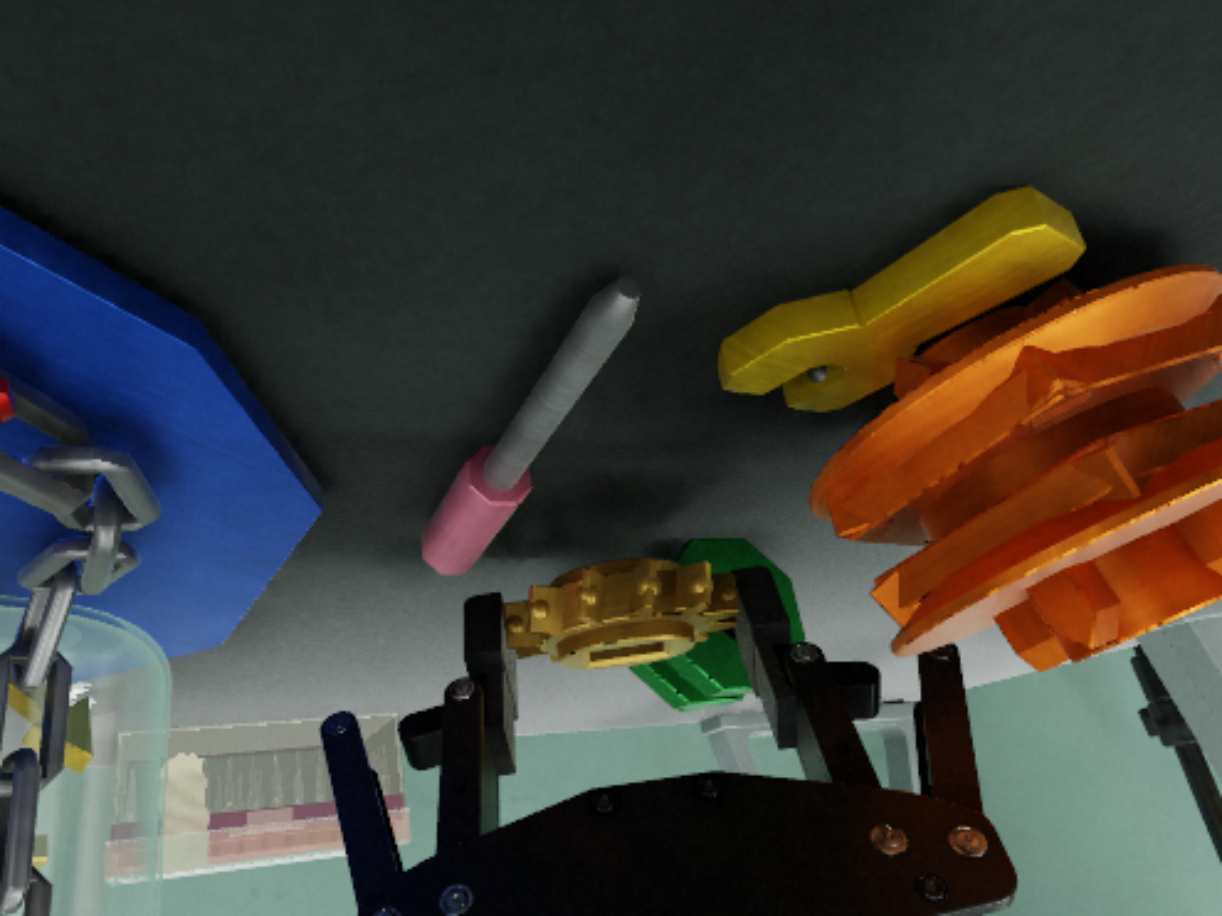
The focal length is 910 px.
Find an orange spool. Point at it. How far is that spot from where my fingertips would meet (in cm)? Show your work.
Where the fingertips would meet: at (622, 623), depth ≈ 18.8 cm
Orange spool: at (1126, 541), depth ≈ 11.1 cm
Ahead = object depth - fingertip depth = 11.1 - 18.8 = -7.7 cm
Right of the fingertips ≈ 5.4 cm
Down from the fingertips ≈ -2.5 cm
Straight-line distance = sqrt(ahead^2 + right^2 + down^2) = sqrt((-7.7)^2 + 5.4^2 + (-2.5)^2) = 9.7 cm
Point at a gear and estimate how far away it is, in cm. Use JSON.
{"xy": [608, 593], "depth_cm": 17.1}
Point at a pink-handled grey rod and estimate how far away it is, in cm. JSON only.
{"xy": [603, 319], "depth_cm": 11.1}
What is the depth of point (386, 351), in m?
0.12
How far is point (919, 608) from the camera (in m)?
0.12
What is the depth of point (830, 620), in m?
0.33
